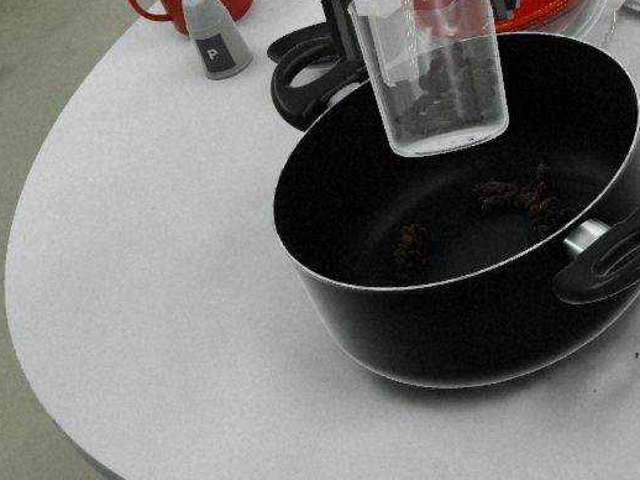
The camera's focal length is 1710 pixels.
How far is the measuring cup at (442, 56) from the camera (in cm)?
93.3
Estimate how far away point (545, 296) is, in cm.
99.4
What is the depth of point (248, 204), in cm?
127.6
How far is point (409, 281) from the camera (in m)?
1.15
